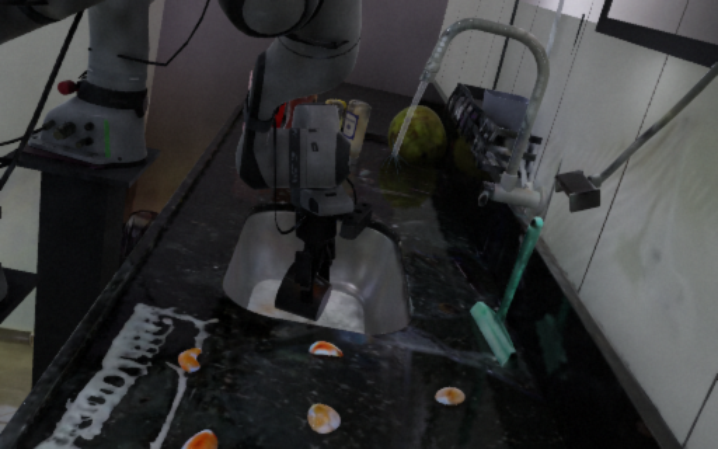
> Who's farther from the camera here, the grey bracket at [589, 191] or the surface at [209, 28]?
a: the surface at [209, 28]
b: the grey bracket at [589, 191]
a
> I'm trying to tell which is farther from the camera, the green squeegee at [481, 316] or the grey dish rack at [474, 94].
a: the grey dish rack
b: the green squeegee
a
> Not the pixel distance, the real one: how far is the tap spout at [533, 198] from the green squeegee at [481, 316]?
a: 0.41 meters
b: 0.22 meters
b
